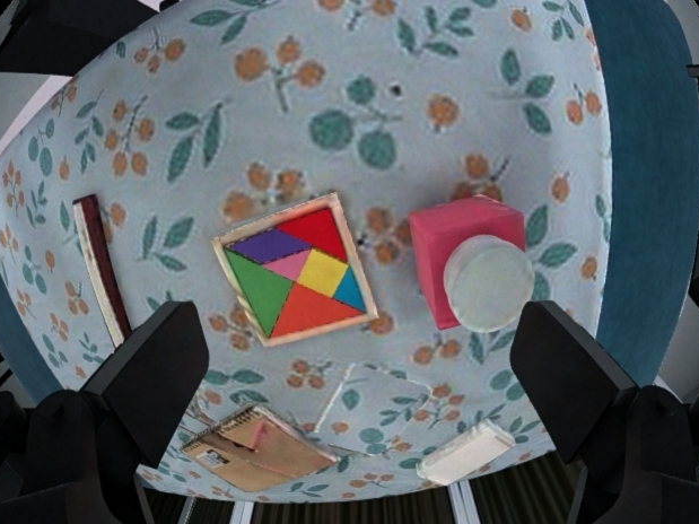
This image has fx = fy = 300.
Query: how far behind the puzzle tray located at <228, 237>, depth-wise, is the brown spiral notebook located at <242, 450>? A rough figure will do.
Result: 4 inches.
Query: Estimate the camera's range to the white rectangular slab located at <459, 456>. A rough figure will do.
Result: 14 inches.
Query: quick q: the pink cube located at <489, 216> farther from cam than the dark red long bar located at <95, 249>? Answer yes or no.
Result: No.
